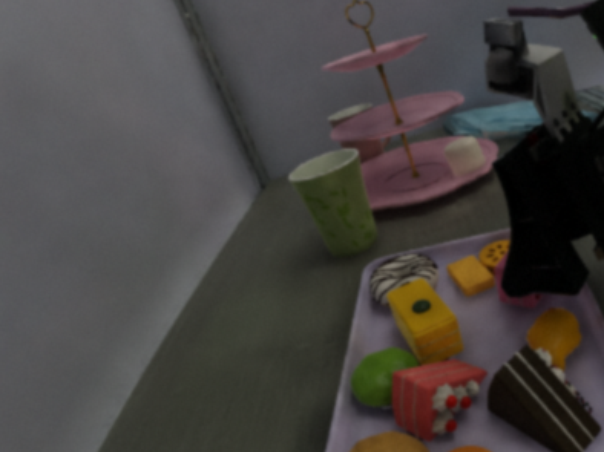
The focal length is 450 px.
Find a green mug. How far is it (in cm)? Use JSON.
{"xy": [336, 213], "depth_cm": 50.1}
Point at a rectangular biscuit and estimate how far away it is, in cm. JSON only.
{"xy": [468, 270], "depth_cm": 40.0}
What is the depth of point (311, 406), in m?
0.348
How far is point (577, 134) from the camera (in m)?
0.256
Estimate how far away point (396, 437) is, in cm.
25.4
